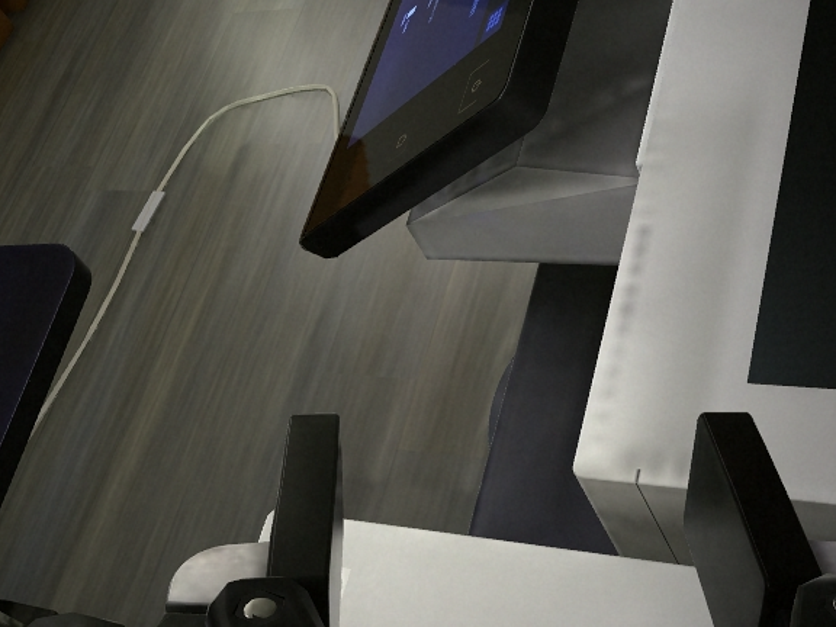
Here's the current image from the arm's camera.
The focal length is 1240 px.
Prompt: Compute the x-y correction (tool frame, no approach) needed to point the gripper at the point at x=537, y=626. Use centimeters.
Response: right 2.9, down 17.3

Prompt: how far from the point at x=614, y=394 are the gripper tips right now
Use centimeters. Just the number.
Response: 23.9

Prompt: By how much should the gripper move forward to bring its tips level with the point at x=537, y=626? Use centimeters. Just the number.
Response: 14.8

